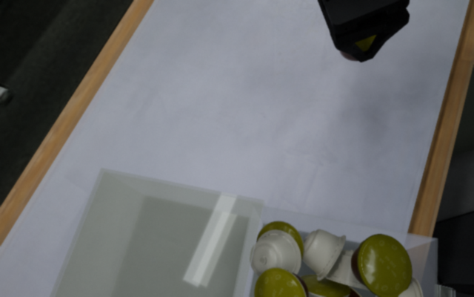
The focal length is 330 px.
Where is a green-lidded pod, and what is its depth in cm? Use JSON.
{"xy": [382, 252], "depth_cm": 30.8}
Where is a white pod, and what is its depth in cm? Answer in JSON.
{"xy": [318, 246], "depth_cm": 34.8}
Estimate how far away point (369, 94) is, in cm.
46.4
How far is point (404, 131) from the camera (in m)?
0.43
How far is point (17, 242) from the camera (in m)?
0.48
